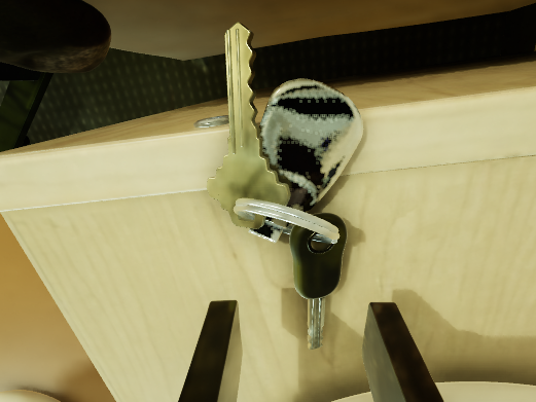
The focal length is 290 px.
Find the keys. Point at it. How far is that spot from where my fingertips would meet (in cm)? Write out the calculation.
Where the fingertips would meet: pixel (303, 323), depth: about 8.2 cm
Keys: pixel (320, 148), depth: about 7.9 cm
Forward = object depth - fingertip depth = 7.9 - 8.2 = -0.3 cm
Right of the fingertips: about 0.4 cm
Down from the fingertips: about -4.9 cm
Distance = sqrt(forward^2 + right^2 + down^2) = sqrt((-0.3)^2 + 0.4^2 + (-4.9)^2) = 4.9 cm
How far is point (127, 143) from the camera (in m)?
0.086
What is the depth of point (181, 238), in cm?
10.2
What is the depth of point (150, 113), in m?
0.794
